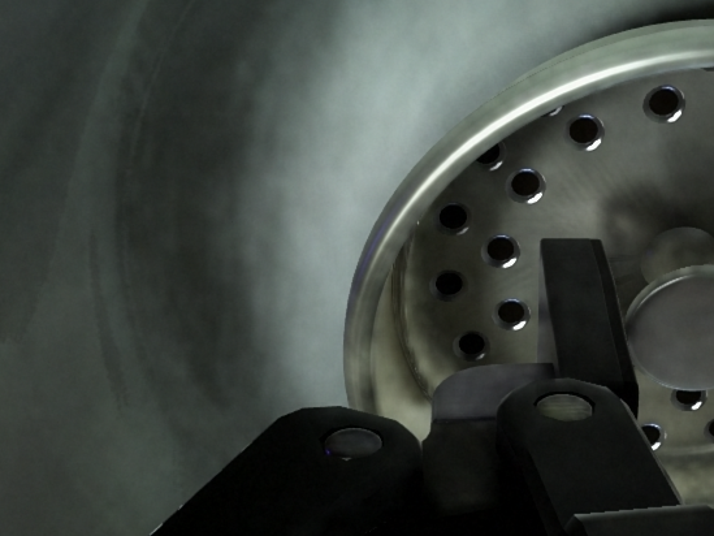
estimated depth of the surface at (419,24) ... 17 centimeters.
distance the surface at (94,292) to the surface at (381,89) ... 4 centimeters.
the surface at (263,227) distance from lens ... 18 centimeters.
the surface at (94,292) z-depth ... 18 centimeters.
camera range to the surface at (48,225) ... 17 centimeters.
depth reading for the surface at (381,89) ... 17 centimeters.
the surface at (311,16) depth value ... 17 centimeters.
